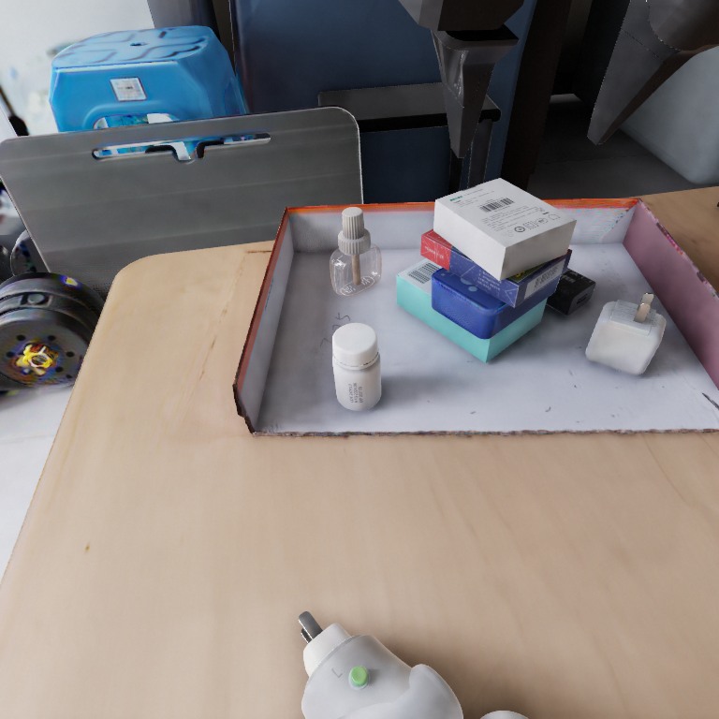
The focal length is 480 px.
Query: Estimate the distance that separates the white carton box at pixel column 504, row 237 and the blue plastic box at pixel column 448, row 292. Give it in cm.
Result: 5.6
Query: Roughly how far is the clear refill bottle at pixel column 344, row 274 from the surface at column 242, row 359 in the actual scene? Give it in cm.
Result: 13.5
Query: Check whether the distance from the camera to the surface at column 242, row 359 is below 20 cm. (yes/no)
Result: no
